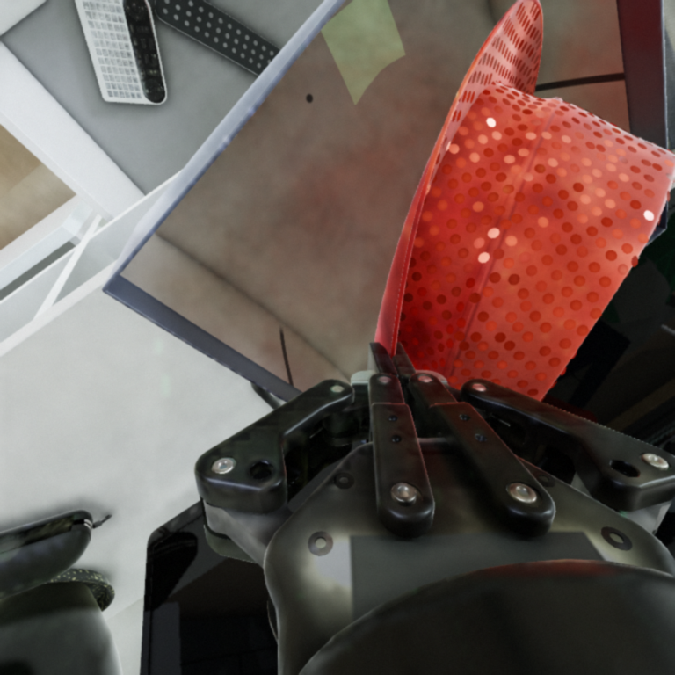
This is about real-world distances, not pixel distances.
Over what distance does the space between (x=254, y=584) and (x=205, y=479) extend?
1.107 ft

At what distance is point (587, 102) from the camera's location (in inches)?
9.60

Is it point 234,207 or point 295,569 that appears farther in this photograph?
point 234,207

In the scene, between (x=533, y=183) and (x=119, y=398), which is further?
(x=119, y=398)

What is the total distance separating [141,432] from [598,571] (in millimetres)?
422

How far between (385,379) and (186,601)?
397mm

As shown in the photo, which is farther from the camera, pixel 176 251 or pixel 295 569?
pixel 176 251

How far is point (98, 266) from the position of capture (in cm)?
40.1

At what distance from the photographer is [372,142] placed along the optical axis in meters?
0.27

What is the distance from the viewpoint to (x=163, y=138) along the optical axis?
59.3 centimetres

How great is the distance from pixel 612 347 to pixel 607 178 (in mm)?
227

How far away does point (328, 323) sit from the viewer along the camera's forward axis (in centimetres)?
35.4

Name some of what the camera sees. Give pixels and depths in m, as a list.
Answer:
- black elongated case (52, 557): 0.352 m
- remote (107, 32): 0.482 m
- red hat (502, 246): 0.145 m

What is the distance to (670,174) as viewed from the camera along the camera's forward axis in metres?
0.15

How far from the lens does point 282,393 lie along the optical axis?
0.24m

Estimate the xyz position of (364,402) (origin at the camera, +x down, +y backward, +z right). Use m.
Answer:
(0.024, -0.120, 0.010)

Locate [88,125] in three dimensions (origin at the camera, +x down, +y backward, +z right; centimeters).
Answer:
(-35.2, -55.0, -41.3)

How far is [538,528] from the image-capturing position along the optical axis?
0.217 feet
